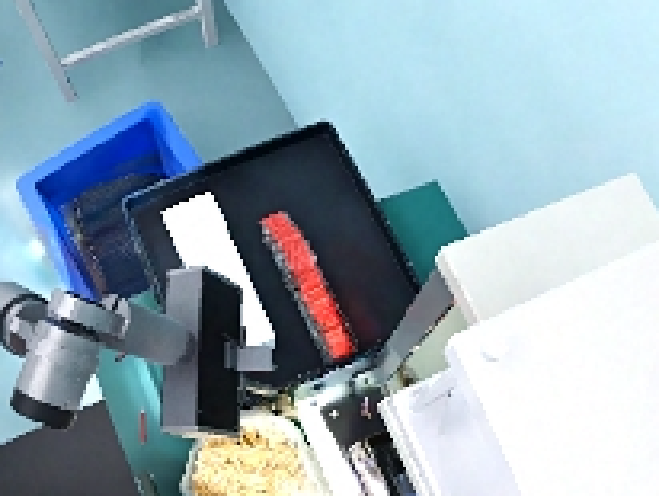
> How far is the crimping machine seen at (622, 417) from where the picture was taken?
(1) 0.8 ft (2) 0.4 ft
1
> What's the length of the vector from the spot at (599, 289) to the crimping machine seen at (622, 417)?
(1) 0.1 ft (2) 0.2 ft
2
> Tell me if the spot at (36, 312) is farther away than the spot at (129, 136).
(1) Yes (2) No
2
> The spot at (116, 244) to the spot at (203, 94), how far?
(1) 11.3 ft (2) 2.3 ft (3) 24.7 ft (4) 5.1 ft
2
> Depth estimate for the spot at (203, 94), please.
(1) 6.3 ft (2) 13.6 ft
1
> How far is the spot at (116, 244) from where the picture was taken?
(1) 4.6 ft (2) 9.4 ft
1
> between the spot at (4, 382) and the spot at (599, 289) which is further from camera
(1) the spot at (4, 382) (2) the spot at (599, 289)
1
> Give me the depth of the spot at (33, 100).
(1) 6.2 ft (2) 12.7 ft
1
